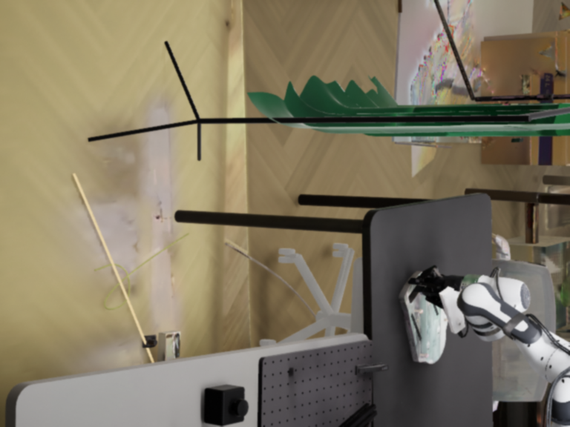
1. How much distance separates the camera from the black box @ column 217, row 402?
about 8.6 feet
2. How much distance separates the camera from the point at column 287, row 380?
about 9.5 feet
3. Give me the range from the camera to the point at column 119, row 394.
about 8.0 feet
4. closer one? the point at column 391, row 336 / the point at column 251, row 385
the point at column 251, row 385
